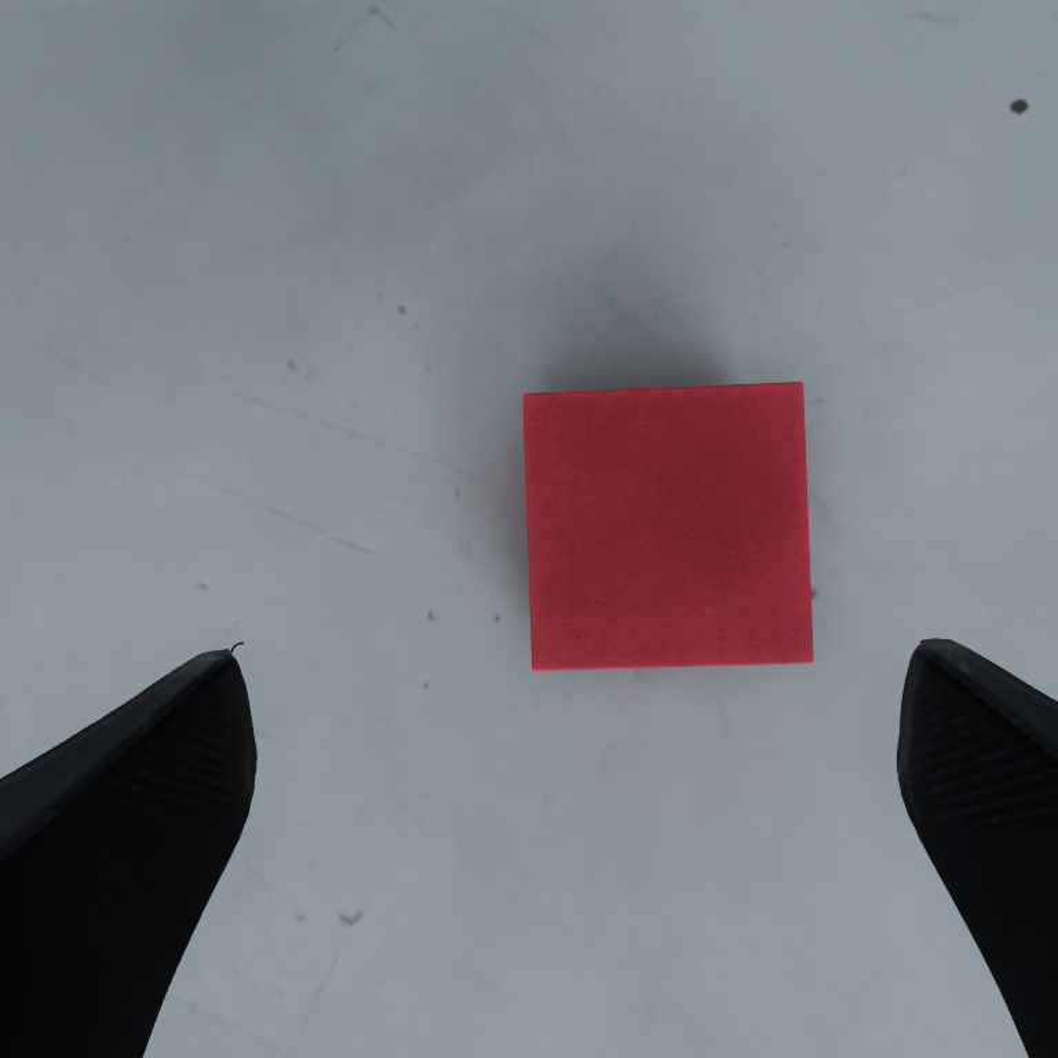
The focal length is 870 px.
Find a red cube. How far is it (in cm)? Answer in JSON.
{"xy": [715, 559], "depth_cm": 15.4}
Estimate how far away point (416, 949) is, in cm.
20.6
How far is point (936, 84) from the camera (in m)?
0.202
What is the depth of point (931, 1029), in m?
0.201
